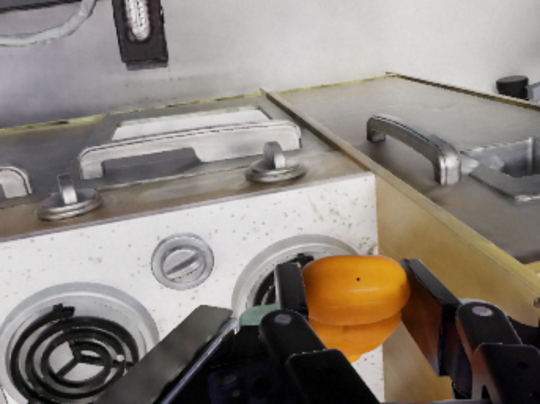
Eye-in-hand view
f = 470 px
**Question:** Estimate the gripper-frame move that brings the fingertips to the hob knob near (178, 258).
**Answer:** 95 mm left; 77 mm down; 220 mm forward.

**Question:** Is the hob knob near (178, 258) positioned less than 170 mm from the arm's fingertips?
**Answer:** No.

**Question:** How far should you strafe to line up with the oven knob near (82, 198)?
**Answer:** 183 mm left.

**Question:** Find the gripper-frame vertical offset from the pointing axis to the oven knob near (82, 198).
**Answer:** 34 mm down.

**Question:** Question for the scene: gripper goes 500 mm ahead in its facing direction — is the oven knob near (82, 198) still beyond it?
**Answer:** No.

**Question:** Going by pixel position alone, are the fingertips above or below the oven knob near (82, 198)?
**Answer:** Below.

